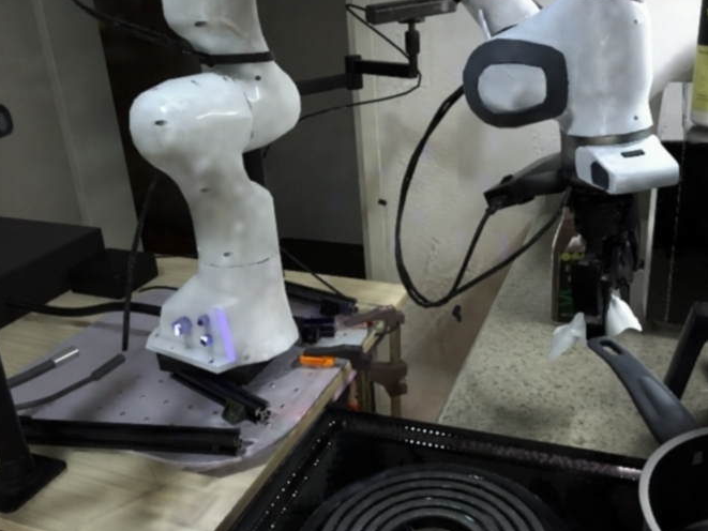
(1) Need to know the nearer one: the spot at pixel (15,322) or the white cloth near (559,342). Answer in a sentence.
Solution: It's the white cloth near (559,342).
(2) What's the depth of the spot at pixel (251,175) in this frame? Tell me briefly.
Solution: Depth: 124.9 cm.
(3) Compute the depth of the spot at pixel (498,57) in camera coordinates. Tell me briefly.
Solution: Estimated at 64.6 cm.
